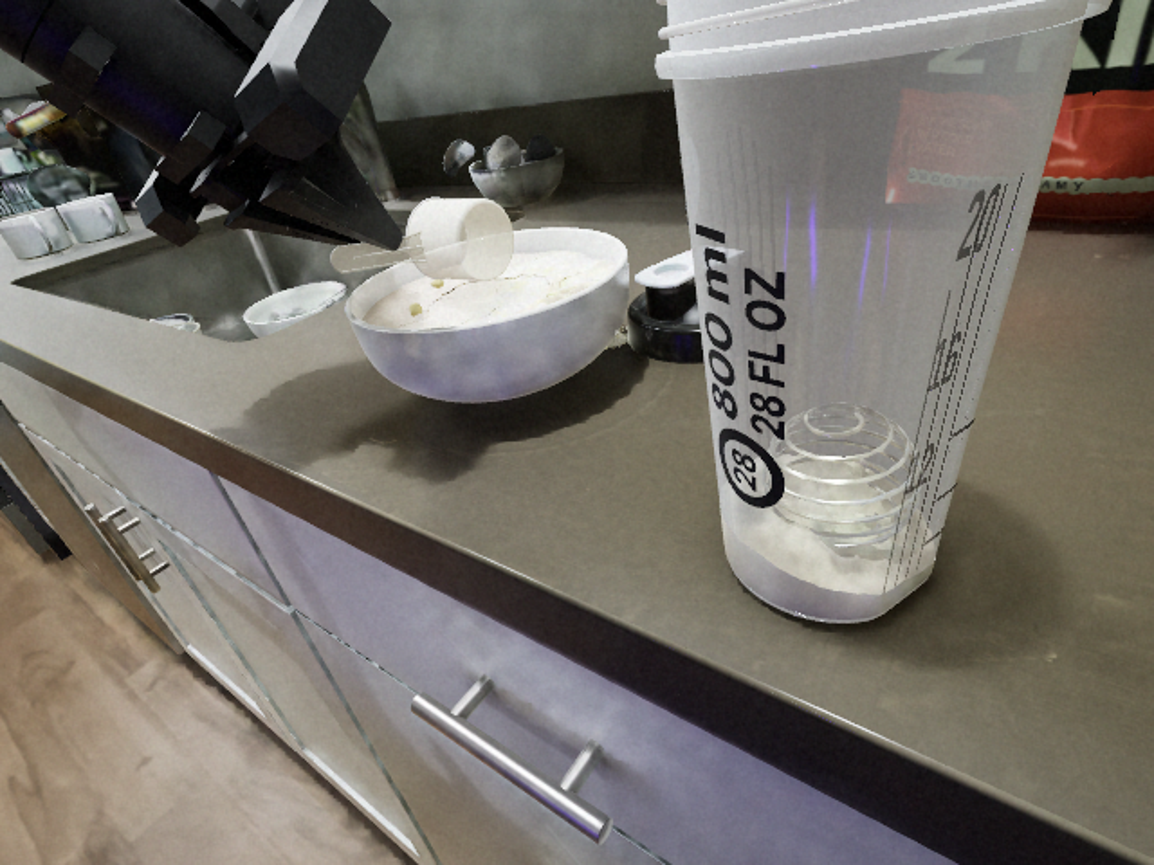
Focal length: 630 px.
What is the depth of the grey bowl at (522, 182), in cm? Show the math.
Real span ~ 10.9 cm
Opposite edges: (478, 186), (562, 173)
Span in pixels = sqrt((562 - 478)**2 + (186 - 173)**2) = 85 px
Depth = focal length * real span / span in pixels = 630 * 10.9 / 85 = 80.8 cm
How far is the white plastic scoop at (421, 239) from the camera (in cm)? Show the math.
Real span ~ 4.0 cm
Opposite edges: (421, 201), (421, 273)
Span in pixels = 273 - 201 = 72 px
Depth = focal length * real span / span in pixels = 630 * 4.0 / 72 = 35.0 cm
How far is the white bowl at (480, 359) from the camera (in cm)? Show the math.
Real span ~ 14.5 cm
Opposite edges: (367, 356), (628, 282)
Span in pixels = sqrt((628 - 367)**2 + (356 - 282)**2) = 271 px
Depth = focal length * real span / span in pixels = 630 * 14.5 / 271 = 33.7 cm
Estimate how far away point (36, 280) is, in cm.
97.2
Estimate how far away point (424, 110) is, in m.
1.01
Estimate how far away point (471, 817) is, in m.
0.56
